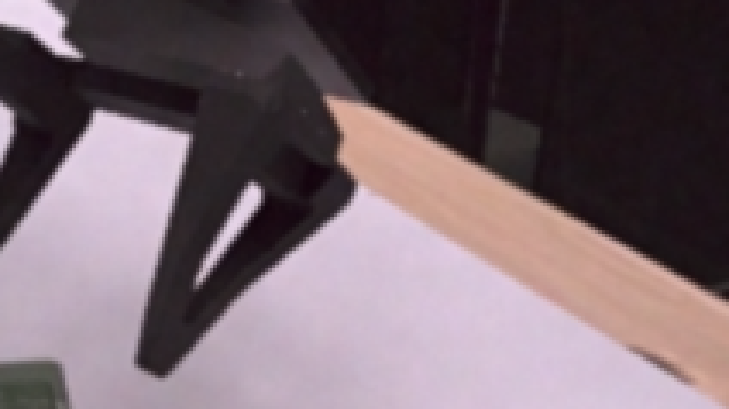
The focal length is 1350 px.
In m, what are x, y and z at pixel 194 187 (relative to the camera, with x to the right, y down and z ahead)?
(-0.042, -0.004, 0.337)

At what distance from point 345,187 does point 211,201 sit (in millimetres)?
54

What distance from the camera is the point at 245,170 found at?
13.25 inches

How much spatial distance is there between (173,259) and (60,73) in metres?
0.093

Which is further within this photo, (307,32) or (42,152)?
(42,152)

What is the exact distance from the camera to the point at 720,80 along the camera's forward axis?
1.730 metres

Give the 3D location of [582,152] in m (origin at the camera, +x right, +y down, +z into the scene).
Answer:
(0.307, -0.074, 1.976)

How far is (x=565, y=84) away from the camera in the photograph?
1983 millimetres

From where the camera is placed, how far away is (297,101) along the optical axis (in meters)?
0.341

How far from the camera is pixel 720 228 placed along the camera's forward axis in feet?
5.812

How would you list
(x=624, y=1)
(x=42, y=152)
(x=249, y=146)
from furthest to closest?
(x=624, y=1)
(x=42, y=152)
(x=249, y=146)

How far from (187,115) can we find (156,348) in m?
0.077

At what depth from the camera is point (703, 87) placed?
5.761ft

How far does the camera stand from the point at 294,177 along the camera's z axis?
368 mm

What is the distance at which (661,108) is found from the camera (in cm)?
182.4

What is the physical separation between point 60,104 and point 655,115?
4.953 feet

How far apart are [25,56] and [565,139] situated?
166.4 cm

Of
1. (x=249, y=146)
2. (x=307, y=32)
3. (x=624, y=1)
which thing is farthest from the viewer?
(x=624, y=1)

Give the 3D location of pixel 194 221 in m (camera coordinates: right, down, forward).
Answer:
(-0.042, 0.004, 0.337)

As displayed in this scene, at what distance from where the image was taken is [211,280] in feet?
1.194

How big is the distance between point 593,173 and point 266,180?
64.48 inches
